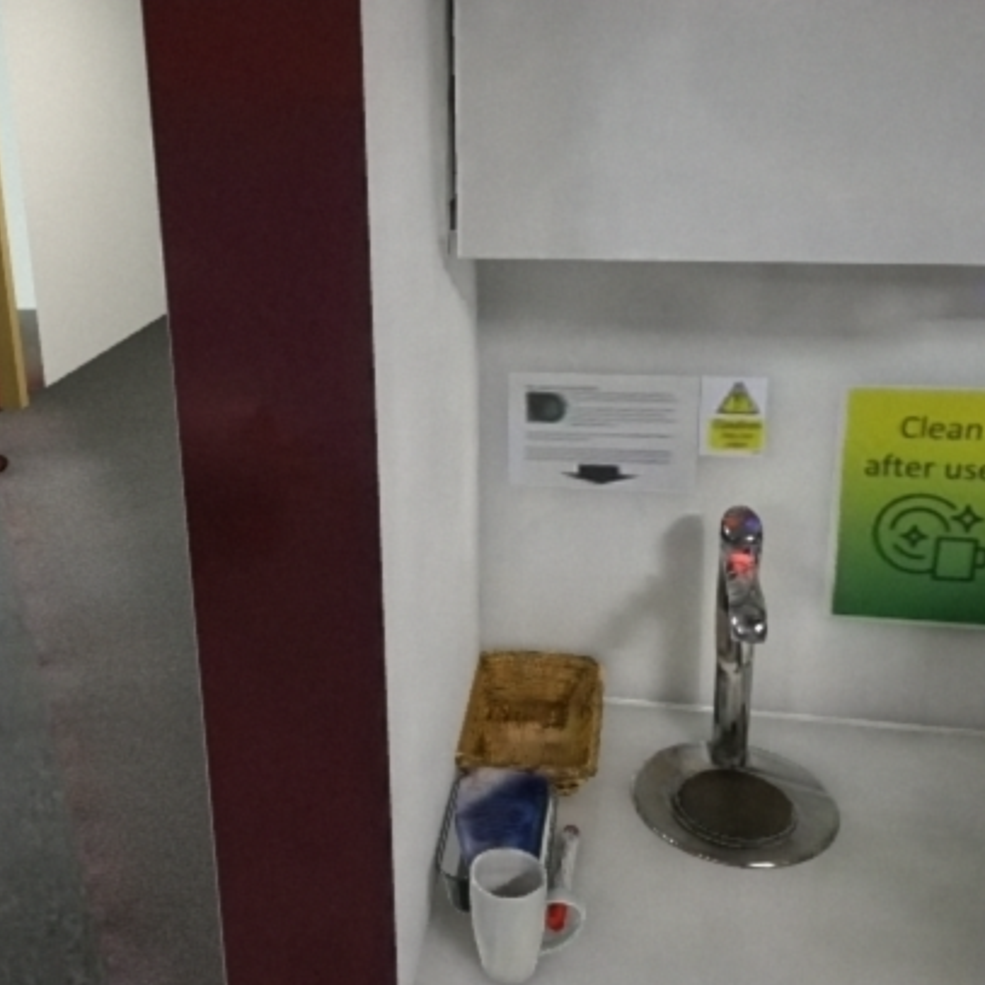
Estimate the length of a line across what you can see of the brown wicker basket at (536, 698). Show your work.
Physical size: about 16.6 cm
Edge pixels: (469, 700), (599, 732)
Size in the image = sqrt((599 - 469)^2 + (732 - 700)^2) = 134 px
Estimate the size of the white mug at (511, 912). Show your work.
Physical size: about 10.8 cm
Edge pixels: (469, 870), (551, 952)
Size in the image = sqrt((551 - 469)^2 + (952 - 870)^2) = 116 px
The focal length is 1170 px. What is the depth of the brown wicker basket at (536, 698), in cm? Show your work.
Depth = focal length * physical size / size in the image = 1170 * 16.6 / 134 = 144.9 cm
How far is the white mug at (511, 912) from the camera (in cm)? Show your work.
Depth = focal length * physical size / size in the image = 1170 * 10.8 / 116 = 108.9 cm
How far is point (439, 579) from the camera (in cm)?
116.7
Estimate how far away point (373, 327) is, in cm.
83.8
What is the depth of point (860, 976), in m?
1.06
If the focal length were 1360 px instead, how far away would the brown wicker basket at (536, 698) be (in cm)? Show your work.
Depth = focal length * physical size / size in the image = 1360 * 16.6 / 134 = 168.5 cm
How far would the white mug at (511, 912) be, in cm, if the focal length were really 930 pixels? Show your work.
Depth = focal length * physical size / size in the image = 930 * 10.8 / 116 = 86.6 cm
